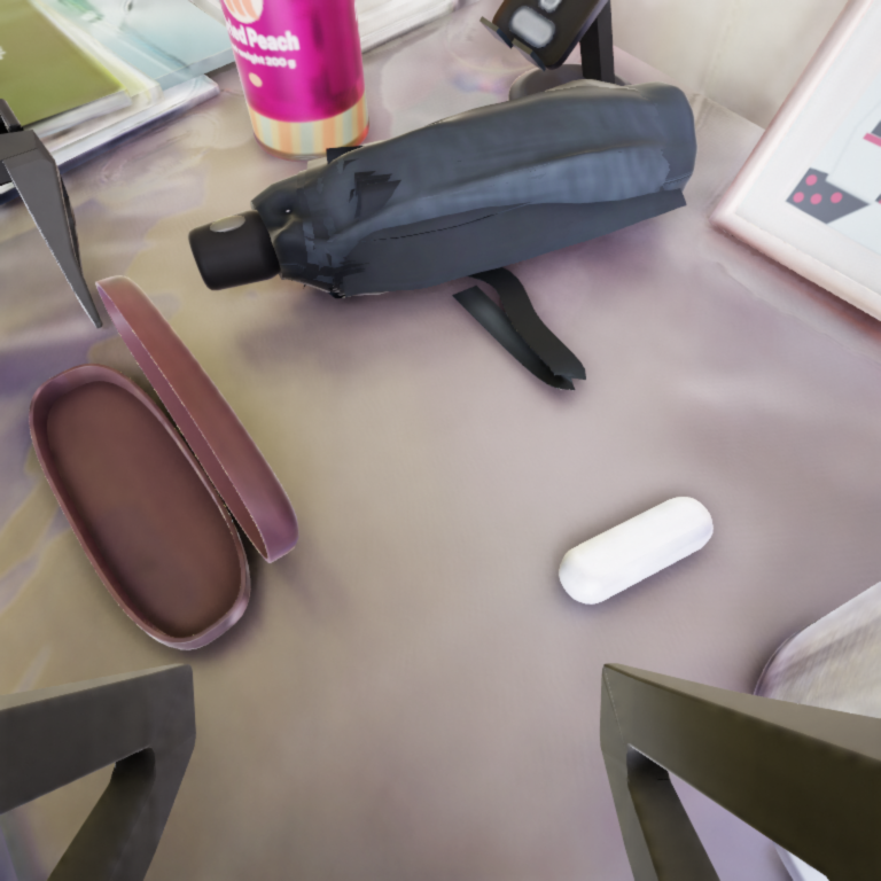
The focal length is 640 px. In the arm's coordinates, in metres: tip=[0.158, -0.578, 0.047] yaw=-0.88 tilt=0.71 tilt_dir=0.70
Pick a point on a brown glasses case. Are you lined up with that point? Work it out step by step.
Brown glasses case: at (112, 421)
Spot straight below the gripper: (422, 783)
Gap right in the image: about -0.150 m
Gap up in the image: about 0.153 m
Image right, in the arm's axes = (cos(yaw), sin(yaw)) = (cos(-0.88), sin(-0.88)) = (0.637, -0.771)
Image up, in the arm's axes = (-sin(yaw), cos(yaw)) = (0.771, 0.637)
Move = gap right * image right + gap up * image up = -0.150 * (0.637, -0.771) + 0.153 * (0.771, 0.637) = (0.022, 0.213) m
Goal = tip + move = (0.158, -0.578) + (0.022, 0.213) = (0.180, -0.365) m
Distance to move = sqrt(0.022^2 + 0.213^2) = 0.214 m
Lined up (within 0.02 m)? 0.214 >= 0.02, so no
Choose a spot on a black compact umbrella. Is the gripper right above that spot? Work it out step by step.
Black compact umbrella: at (364, 217)
Spot straight below the gripper: (422, 783)
Gap right in the image: about -0.030 m
Gap up in the image: about 0.236 m
Image right, in the arm's axes = (cos(yaw), sin(yaw)) = (cos(-0.88), sin(-0.88)) = (0.637, -0.771)
Image up, in the arm's axes = (-sin(yaw), cos(yaw)) = (0.771, 0.637)
Move = gap right * image right + gap up * image up = -0.030 * (0.637, -0.771) + 0.236 * (0.771, 0.637) = (0.163, 0.173) m
Goal = tip + move = (0.158, -0.578) + (0.163, 0.173) = (0.321, -0.405) m
Distance to move = sqrt(0.163^2 + 0.173^2) = 0.238 m
Lined up (within 0.02 m)? 0.238 >= 0.02, so no
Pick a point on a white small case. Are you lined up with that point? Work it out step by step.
White small case: at (657, 531)
Spot straight below the gripper: (422, 783)
Gap right in the image: about 0.094 m
Gap up in the image: about 0.088 m
Image right, in the arm's axes = (cos(yaw), sin(yaw)) = (cos(-0.88), sin(-0.88)) = (0.637, -0.771)
Image up, in the arm's axes = (-sin(yaw), cos(yaw)) = (0.771, 0.637)
Move = gap right * image right + gap up * image up = 0.094 * (0.637, -0.771) + 0.088 * (0.771, 0.637) = (0.128, -0.016) m
Goal = tip + move = (0.158, -0.578) + (0.128, -0.016) = (0.286, -0.594) m
Distance to move = sqrt(0.128^2 + (-0.016)^2) = 0.129 m
Lined up (within 0.02 m)? 0.129 >= 0.02, so no
